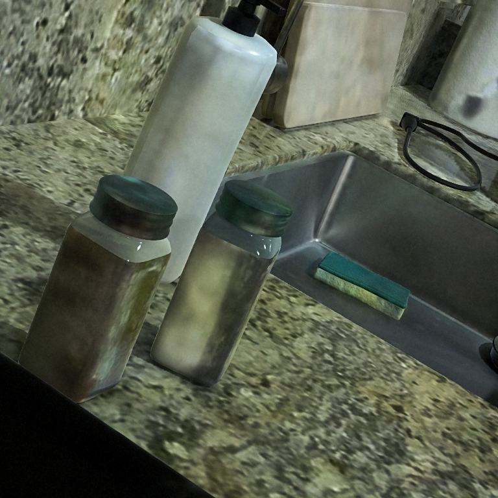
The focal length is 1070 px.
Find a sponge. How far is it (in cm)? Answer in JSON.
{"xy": [389, 296], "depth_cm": 124.0}
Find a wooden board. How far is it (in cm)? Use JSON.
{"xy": [353, 58], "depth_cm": 139.8}
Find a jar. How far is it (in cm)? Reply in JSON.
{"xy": [222, 286], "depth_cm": 62.1}
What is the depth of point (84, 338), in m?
0.557
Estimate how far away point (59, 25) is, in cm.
91.6
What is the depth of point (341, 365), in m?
0.745
